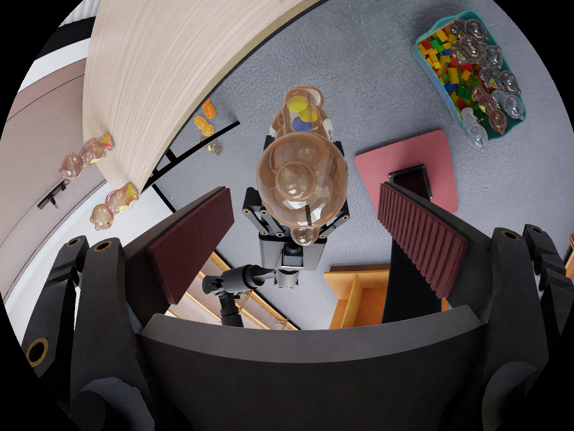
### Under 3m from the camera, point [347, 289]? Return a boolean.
true

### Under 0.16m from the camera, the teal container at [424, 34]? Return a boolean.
false

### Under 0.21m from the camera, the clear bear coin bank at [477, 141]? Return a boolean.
false

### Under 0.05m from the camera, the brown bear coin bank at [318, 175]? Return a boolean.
false

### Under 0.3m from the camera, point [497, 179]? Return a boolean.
false

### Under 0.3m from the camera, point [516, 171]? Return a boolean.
false

